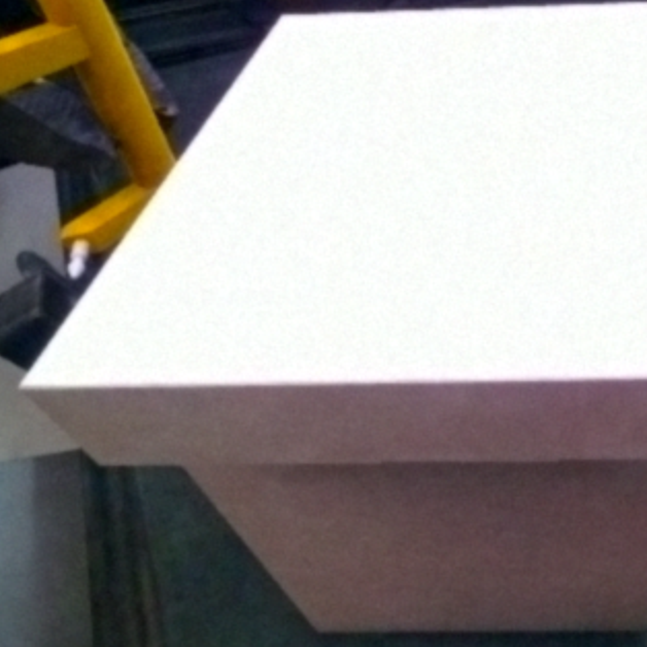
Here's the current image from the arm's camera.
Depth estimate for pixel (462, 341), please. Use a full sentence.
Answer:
The camera is separated from pixel (462, 341) by 6.0 centimetres.
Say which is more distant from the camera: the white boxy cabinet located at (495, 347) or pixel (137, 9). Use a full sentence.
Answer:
Given the white boxy cabinet located at (495, 347) and pixel (137, 9), the farther one from the lens is pixel (137, 9).
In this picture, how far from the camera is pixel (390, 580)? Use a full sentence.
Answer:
The distance between the camera and pixel (390, 580) comes out to 14.9 centimetres.
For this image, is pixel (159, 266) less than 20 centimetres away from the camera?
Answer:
yep
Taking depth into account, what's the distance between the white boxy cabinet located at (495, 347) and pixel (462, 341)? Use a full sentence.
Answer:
As the crow flies, the white boxy cabinet located at (495, 347) to pixel (462, 341) is 0.4 centimetres.
